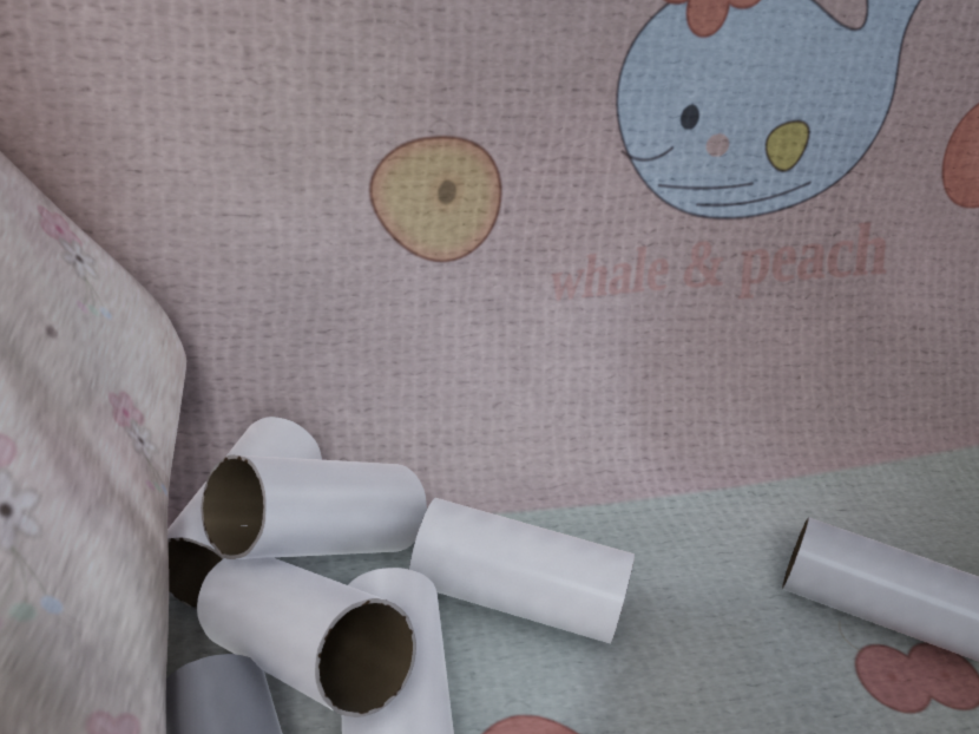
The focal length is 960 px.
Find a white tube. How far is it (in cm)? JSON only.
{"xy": [253, 600], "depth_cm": 37.2}
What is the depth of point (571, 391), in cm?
55.3
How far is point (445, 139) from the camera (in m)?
0.480
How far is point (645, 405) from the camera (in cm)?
56.5
